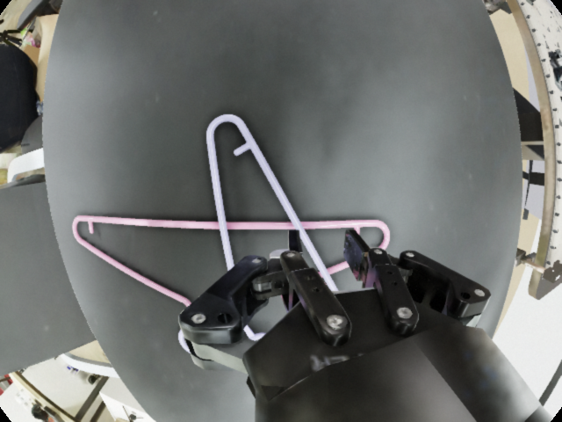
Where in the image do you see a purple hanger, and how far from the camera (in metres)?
[210, 129], 0.199 metres

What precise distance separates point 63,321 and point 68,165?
476mm

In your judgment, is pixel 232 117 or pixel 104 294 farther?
pixel 104 294

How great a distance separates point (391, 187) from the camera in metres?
0.224

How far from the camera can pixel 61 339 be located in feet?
1.186

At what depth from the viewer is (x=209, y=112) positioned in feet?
0.687

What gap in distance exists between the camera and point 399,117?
21.1 cm

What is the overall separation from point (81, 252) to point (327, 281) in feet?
1.044

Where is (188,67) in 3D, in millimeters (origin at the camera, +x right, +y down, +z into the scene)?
(-96, -148, 200)

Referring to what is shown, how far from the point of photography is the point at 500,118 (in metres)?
0.206

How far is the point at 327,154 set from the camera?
0.218 meters

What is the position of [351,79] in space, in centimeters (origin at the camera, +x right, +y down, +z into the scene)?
(7.1, -13.1, 20.4)

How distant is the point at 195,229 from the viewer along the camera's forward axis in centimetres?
23.0

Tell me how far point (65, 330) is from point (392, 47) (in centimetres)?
86.6

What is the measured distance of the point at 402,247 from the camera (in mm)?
236

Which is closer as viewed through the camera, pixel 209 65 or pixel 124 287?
pixel 209 65

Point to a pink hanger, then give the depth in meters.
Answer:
(193, 223), 0.222 meters

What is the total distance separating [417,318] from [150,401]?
486 mm
